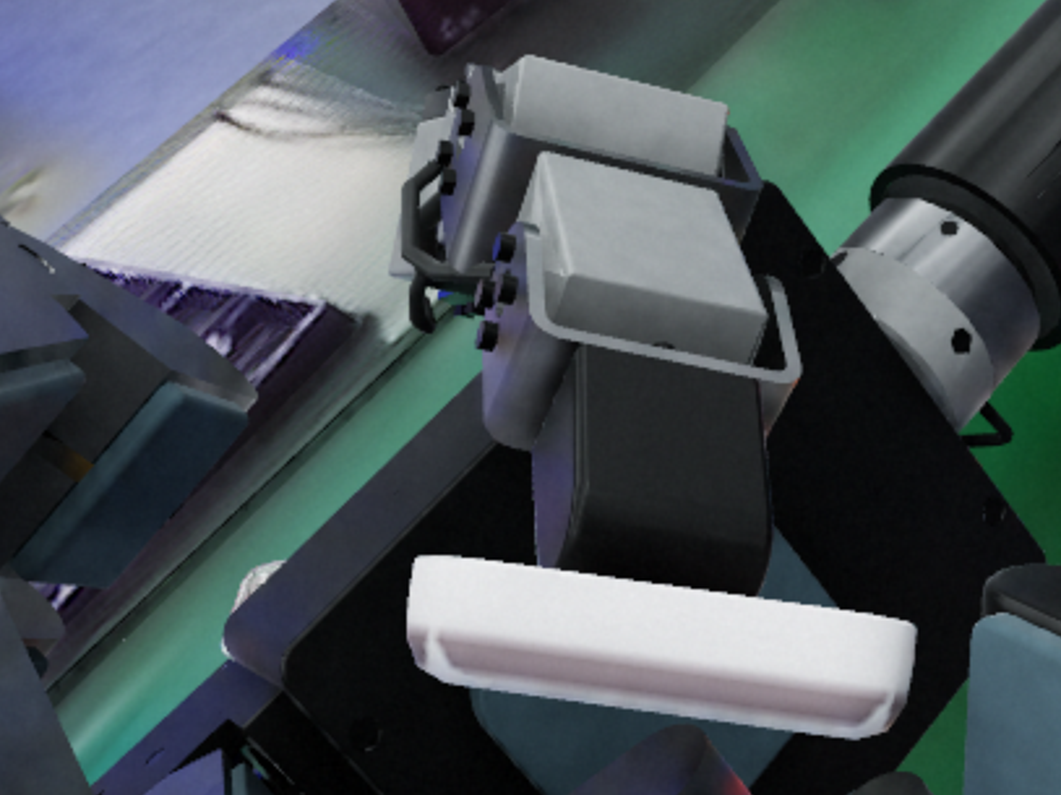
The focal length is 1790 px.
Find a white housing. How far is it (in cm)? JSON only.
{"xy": [486, 634], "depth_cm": 17.3}
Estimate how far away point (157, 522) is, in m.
0.175
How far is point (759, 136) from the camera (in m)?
0.977
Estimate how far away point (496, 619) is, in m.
0.173
